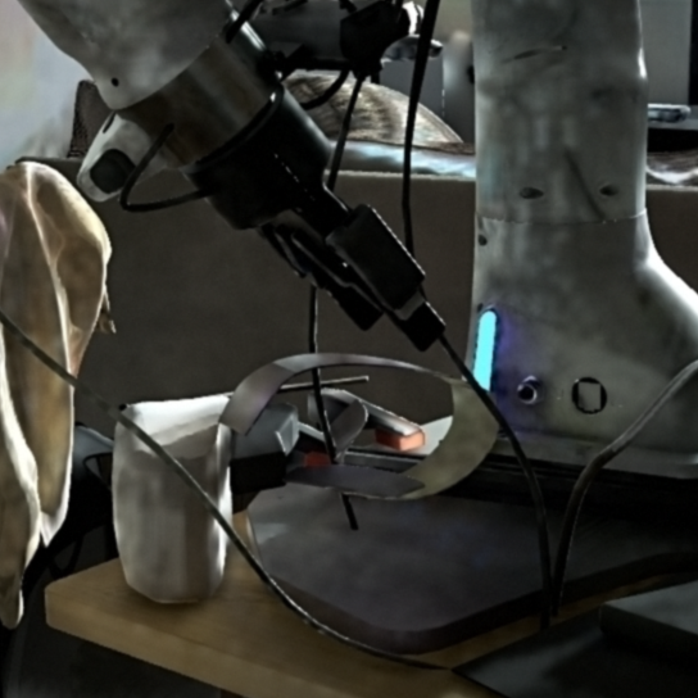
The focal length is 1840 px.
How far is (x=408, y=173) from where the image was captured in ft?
3.672

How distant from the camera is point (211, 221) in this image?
2316 mm

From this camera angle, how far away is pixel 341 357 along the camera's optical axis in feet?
3.601

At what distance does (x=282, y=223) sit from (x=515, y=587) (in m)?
0.248

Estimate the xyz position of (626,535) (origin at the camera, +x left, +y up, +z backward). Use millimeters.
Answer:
(-165, -111, -1093)

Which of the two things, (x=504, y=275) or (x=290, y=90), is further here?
(x=290, y=90)

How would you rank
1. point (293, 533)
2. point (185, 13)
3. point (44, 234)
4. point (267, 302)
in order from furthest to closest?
1. point (267, 302)
2. point (44, 234)
3. point (293, 533)
4. point (185, 13)

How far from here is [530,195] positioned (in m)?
1.141

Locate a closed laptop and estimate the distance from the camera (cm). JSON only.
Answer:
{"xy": [697, 621], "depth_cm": 94.4}

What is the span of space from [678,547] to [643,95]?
11.16 inches

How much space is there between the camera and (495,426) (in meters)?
1.127

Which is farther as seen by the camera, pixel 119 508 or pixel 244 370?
pixel 244 370

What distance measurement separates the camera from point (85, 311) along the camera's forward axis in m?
1.538

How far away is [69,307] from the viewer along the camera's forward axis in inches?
59.88

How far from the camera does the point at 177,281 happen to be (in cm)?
237.1

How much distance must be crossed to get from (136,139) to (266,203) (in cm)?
7.9

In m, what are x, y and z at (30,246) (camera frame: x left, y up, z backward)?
(0.258, 0.082, -1.485)

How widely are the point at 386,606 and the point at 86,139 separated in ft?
5.129
